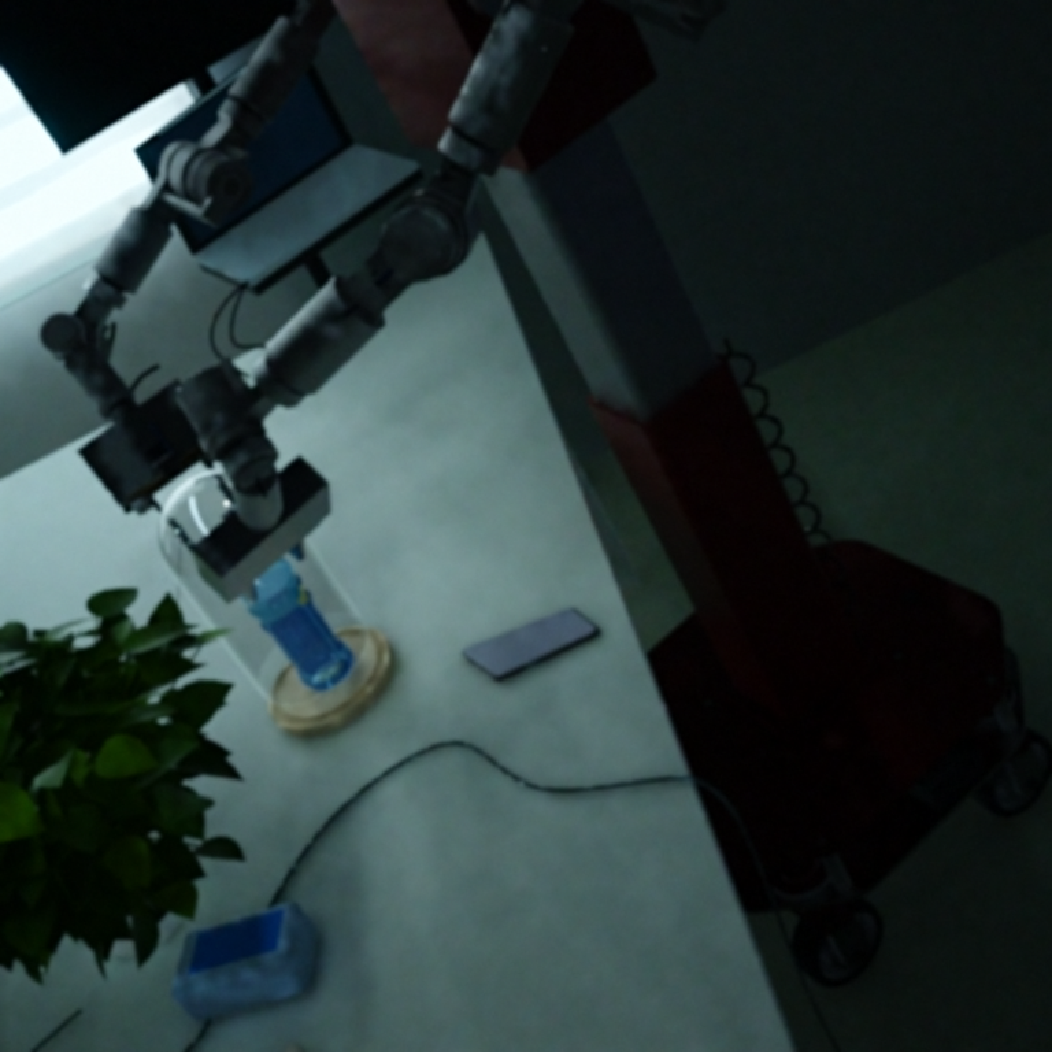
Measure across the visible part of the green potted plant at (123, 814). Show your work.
Physical span ≈ 38.5 cm
Endpoints: (123, 587), (123, 956)
Span in the image = 956 − 587 = 369 px
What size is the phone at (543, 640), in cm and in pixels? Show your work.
Physical span ≈ 14.2 cm
Endpoints: (476, 666), (593, 622)
Span in the image = √((593 − 476)² + (666 − 622)²) = 125 px
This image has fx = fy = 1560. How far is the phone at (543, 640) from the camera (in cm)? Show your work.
Distance from the camera = focal length × physical span ÷ span in the image = 1560 × 14.2 ÷ 125 = 177.2 cm
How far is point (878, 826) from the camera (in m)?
2.031
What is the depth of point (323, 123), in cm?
280.0
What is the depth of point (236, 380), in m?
1.400
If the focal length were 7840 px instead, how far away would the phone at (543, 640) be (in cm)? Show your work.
Distance from the camera = focal length × physical span ÷ span in the image = 7840 × 14.2 ÷ 125 = 890.6 cm
